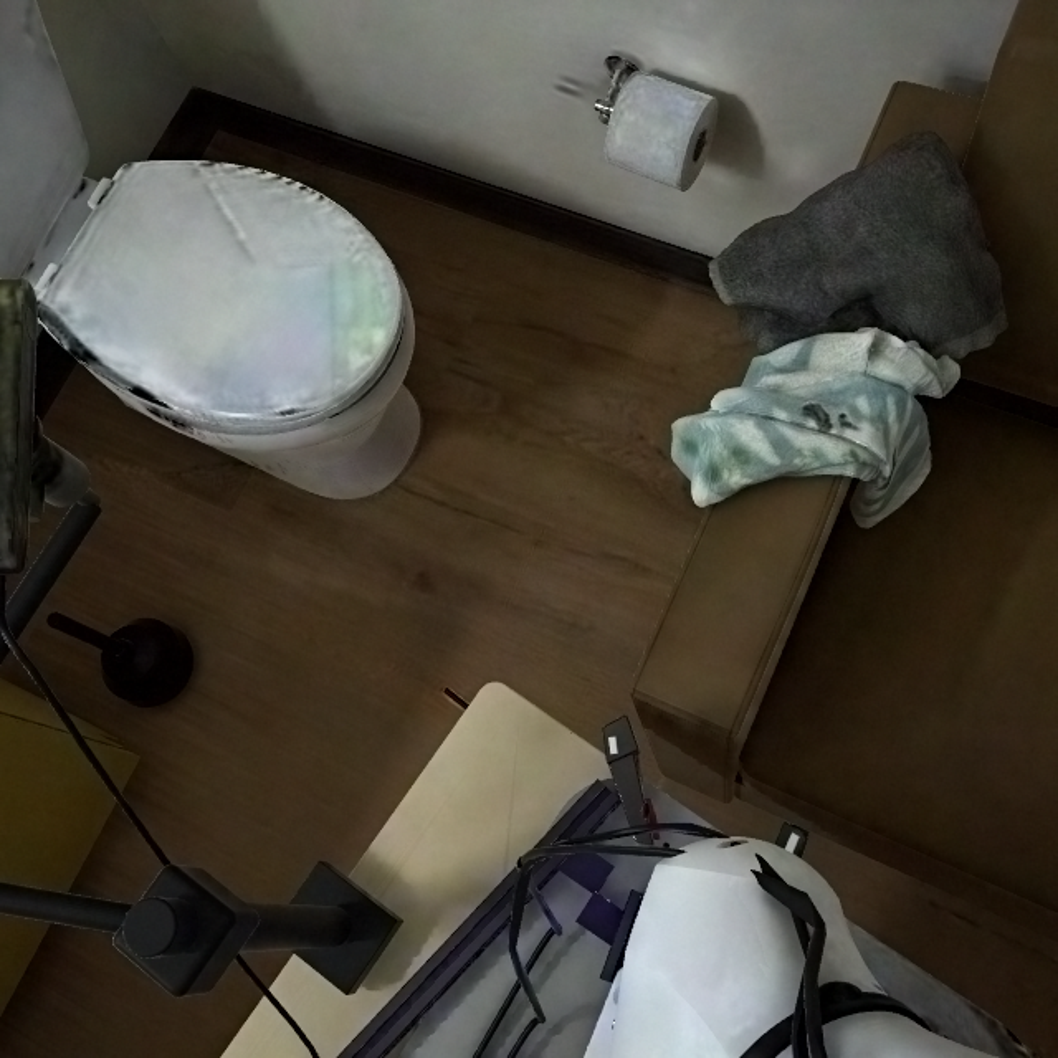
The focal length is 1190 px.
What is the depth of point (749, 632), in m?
1.07
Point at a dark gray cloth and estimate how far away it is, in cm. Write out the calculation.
Position in the image: (880, 219)
Opposite edges: (758, 348), (981, 221)
Size in pixels = √((981 − 758)² + (348 − 221)²) = 257 px
True size ≈ 23.0 cm
Depth = focal length × true size / size in pixels = 1190 × 23.0 / 257 = 106.5 cm
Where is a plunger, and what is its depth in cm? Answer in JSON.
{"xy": [141, 650], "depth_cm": 181.3}
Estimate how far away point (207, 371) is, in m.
1.53
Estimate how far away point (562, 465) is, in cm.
191.1
